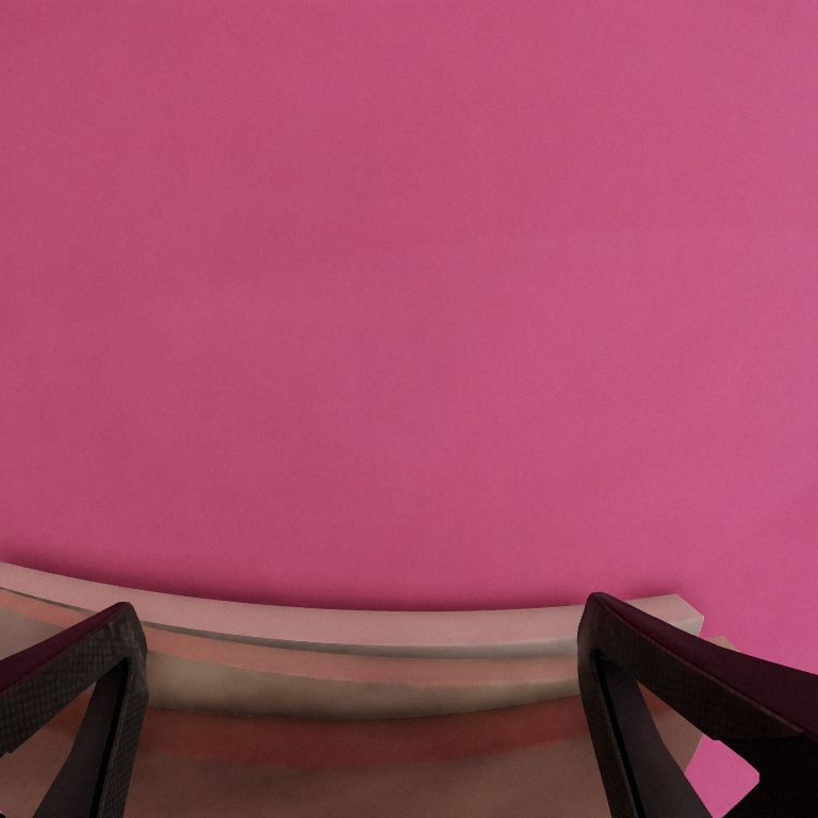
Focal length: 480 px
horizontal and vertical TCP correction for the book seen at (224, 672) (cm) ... left: 3.3; down: 2.2
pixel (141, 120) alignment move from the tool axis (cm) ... left: 6.4; up: 11.7
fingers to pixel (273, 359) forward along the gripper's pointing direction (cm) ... 5.5
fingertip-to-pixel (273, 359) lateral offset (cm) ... left: 2.1
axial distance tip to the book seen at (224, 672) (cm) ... 0.7
